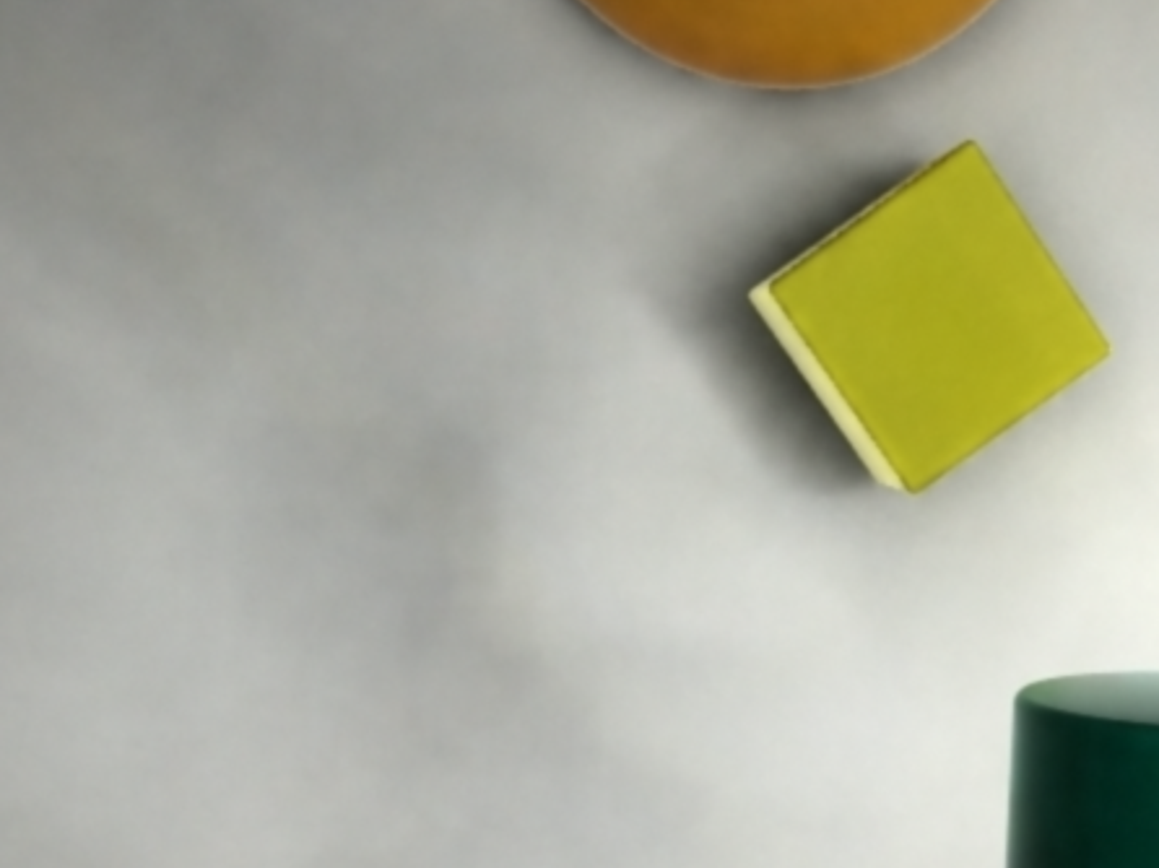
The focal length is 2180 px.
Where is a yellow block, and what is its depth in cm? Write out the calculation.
Position in the image: (884, 320)
Endpoints: (857, 213), (1007, 428)
Apparent size = sqrt((1007 - 857)**2 + (428 - 213)**2) = 262 px
Physical size ~ 3.0 cm
Depth = focal length * physical size / apparent size = 2180 * 3.0 / 262 = 25.0 cm
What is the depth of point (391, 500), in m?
0.276
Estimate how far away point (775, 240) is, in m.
0.277
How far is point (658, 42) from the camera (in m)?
0.266
